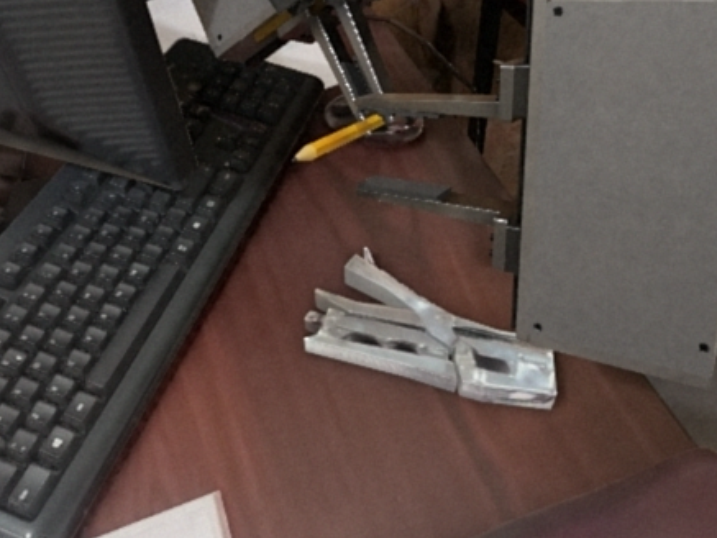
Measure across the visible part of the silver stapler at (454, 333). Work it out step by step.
Real span ~ 16.6 cm
Opposite edges: (315, 293), (552, 362)
Span in pixels = sqrt((552 - 315)**2 + (362 - 293)**2) = 247 px
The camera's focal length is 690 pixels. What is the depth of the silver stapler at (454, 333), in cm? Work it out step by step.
Depth = focal length * real span / span in pixels = 690 * 16.6 / 247 = 46.4 cm
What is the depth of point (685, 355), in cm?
29.0
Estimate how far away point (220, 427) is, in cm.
44.4
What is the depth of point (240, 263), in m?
0.542
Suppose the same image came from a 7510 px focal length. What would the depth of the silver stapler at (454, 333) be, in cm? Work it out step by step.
Depth = focal length * real span / span in pixels = 7510 * 16.6 / 247 = 504.7 cm
